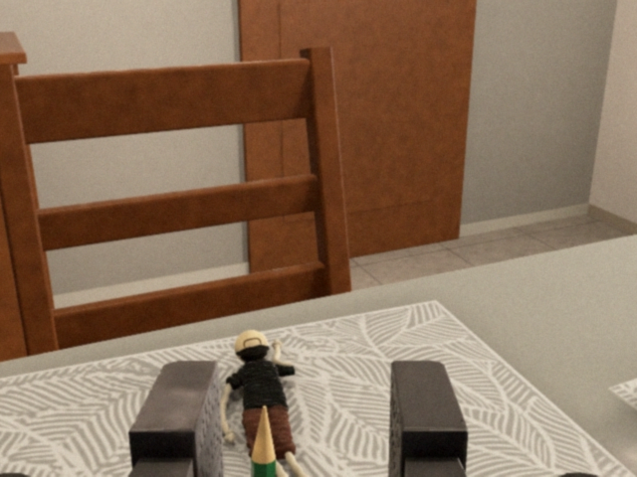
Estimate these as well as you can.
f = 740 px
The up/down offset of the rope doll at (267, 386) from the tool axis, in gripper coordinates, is 19.3 cm down.
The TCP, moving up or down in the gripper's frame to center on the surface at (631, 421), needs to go 21.3 cm down.
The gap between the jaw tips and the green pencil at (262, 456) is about 11.7 cm.
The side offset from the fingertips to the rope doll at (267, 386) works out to 4.2 cm left.
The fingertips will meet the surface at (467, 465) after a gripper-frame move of 8.2 cm right, 21.4 cm down and 28.9 cm forward.
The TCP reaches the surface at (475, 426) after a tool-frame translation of 9.3 cm right, 21.2 cm down and 32.7 cm forward.
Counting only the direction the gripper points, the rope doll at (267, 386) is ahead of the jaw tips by 34.7 cm.
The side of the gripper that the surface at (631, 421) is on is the right.
